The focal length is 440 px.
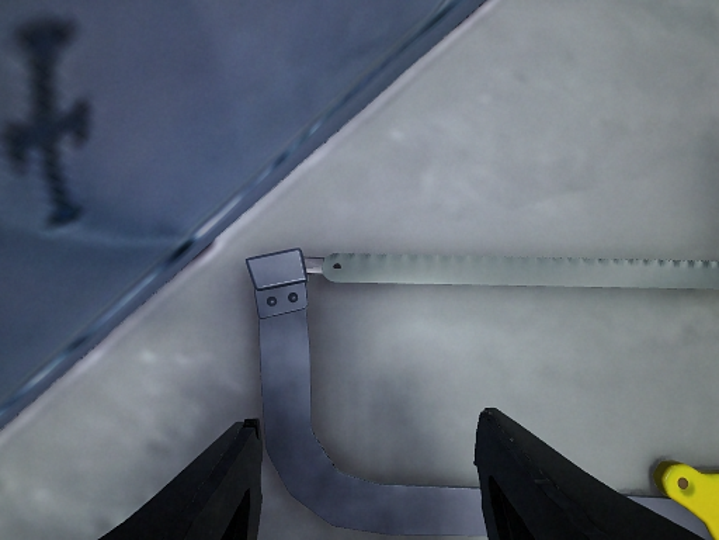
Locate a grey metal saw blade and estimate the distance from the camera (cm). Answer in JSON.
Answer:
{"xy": [565, 276], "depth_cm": 17.1}

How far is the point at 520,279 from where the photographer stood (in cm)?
16.9

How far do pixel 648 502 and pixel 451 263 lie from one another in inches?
4.61

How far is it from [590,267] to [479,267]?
45 mm

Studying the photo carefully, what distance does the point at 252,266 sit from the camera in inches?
6.58

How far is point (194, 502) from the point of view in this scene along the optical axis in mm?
64

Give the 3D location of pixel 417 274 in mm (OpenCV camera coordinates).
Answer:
(22, 2, 167)

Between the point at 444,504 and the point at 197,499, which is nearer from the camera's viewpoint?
the point at 197,499

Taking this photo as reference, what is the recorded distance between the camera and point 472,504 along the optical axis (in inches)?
6.37

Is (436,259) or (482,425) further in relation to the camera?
(436,259)

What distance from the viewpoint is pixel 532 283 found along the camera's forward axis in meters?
0.169

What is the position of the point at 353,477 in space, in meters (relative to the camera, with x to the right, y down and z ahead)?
(-0.002, 0.076, 0.161)

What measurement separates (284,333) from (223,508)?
0.097m

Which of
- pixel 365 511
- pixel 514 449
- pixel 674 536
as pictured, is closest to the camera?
pixel 674 536

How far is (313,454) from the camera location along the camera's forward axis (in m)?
0.161

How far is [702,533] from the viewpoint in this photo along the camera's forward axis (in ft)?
0.542

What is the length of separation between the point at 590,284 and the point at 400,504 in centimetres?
11.0

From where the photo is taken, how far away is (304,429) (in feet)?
0.532
